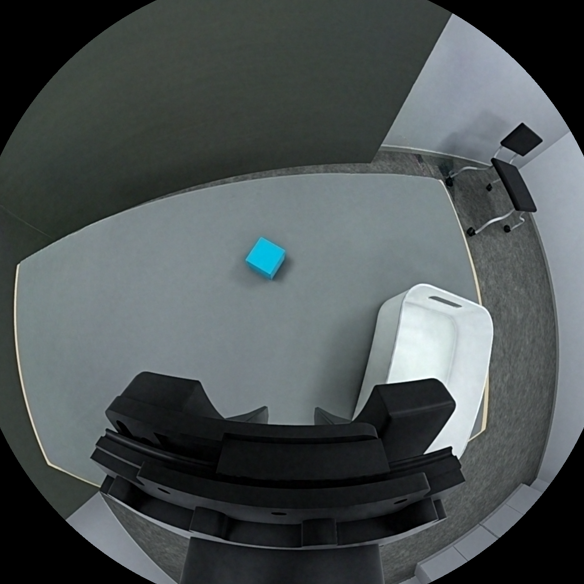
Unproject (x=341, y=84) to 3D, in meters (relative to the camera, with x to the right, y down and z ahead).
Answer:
(0.218, -0.906, 0.648)

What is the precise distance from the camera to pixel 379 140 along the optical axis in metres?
1.058

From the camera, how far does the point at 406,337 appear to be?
13.10 inches

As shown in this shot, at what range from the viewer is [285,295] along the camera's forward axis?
1.089ft

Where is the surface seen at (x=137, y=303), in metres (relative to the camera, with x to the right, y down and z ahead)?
(-0.262, 0.020, 0.311)

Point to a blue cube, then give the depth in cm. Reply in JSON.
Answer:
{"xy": [263, 251], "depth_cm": 29.8}

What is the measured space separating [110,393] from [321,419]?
405 millimetres

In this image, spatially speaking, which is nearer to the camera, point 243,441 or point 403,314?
point 243,441

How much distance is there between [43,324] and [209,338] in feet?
1.515

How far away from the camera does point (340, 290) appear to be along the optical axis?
339mm

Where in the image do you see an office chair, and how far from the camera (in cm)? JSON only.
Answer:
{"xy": [516, 196], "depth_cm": 83.6}

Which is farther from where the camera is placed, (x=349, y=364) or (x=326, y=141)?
(x=326, y=141)

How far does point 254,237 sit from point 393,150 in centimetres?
162.3

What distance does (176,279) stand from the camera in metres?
0.323

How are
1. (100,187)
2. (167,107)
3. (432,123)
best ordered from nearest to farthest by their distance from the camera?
(167,107) → (100,187) → (432,123)

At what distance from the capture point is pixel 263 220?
0.348 meters

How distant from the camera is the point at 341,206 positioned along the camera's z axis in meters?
0.363

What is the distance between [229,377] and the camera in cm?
30.7
